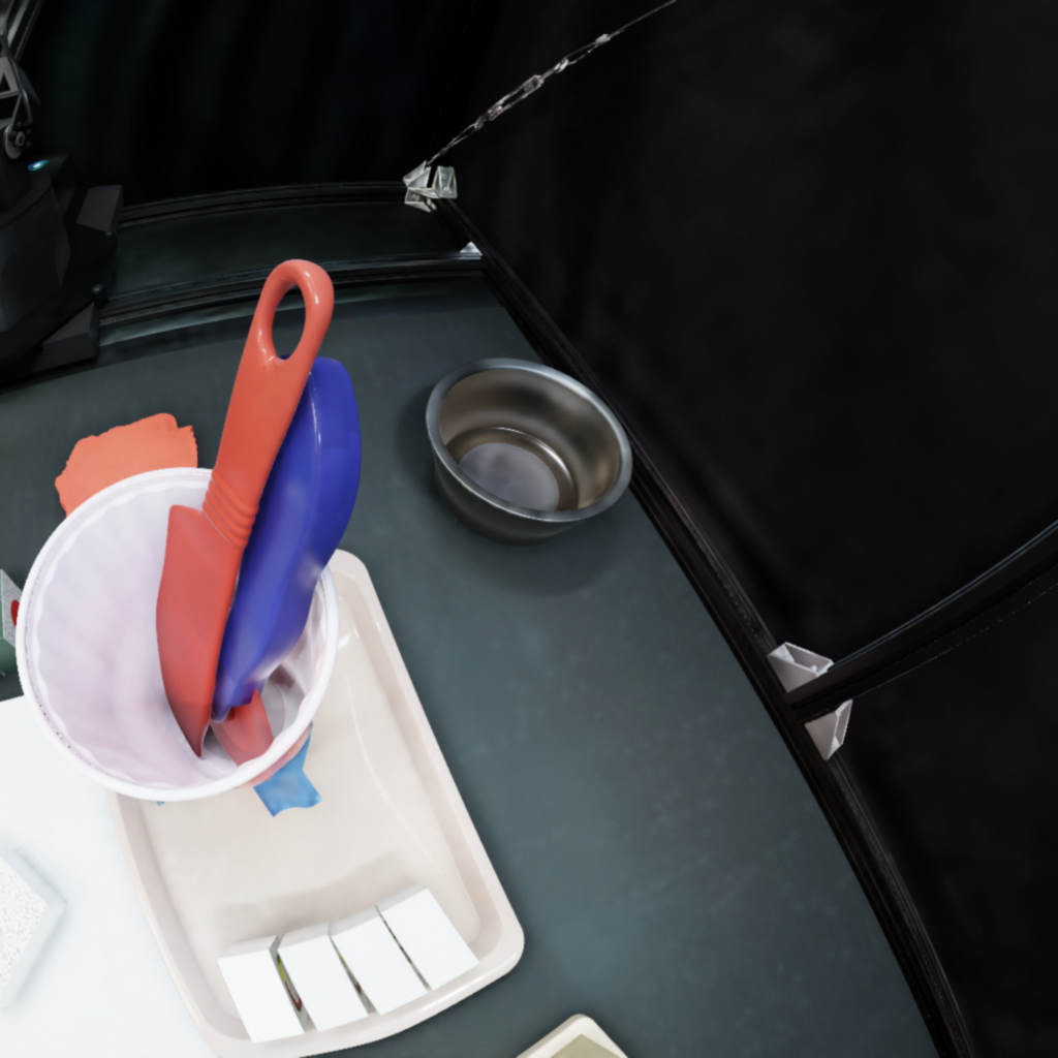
breadth of the metal bowl	11.6cm
the metal bowl camera distance	35.2cm
camera range to the white block at (x=301, y=951)	14.0cm
measured distance the metal bowl at (x=496, y=444) to the white block at (x=301, y=951)	30.0cm
